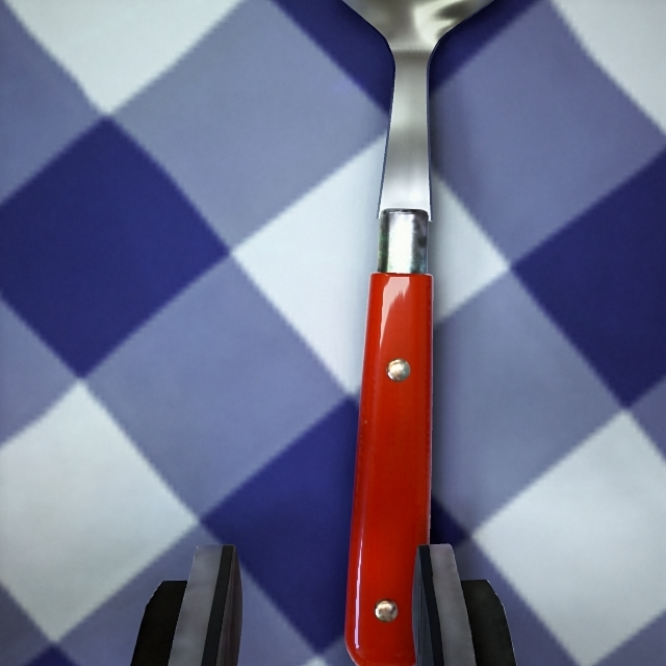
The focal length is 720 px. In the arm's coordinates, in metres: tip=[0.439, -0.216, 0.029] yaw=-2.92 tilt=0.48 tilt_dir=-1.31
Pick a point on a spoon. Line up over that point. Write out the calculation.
Spoon: pixel (399, 343)
Going straight down, the gripper lands at: (327, 522)
Offset right in the image ≈ 0.014 m
Offset up in the image ≈ 0.041 m
Image right, in the arm's axes = (cos(yaw), sin(yaw)) = (cos(-2.92), sin(-2.92)) = (-0.976, -0.220)
Image up, in the arm's axes = (-sin(yaw), cos(yaw)) = (0.220, -0.976)
Move = offset right · image right + offset up · image up = 0.014 · (-0.976, -0.220) + 0.041 · (0.220, -0.976) = (-0.005, -0.043) m
Goal = tip + move = (0.439, -0.216) + (-0.005, -0.043) = (0.434, -0.259) m
Distance to move = √((-0.005)² + (-0.043)²) = 0.043 m
Lined up before moving (within 0.02 m)? 0.043 ≥ 0.02, so no
